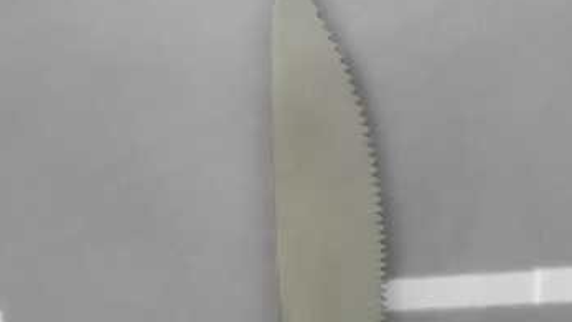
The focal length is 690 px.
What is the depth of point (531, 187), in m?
0.113
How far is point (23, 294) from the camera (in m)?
0.119
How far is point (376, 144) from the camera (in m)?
0.110
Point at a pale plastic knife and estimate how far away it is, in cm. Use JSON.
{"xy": [309, 217], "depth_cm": 11.2}
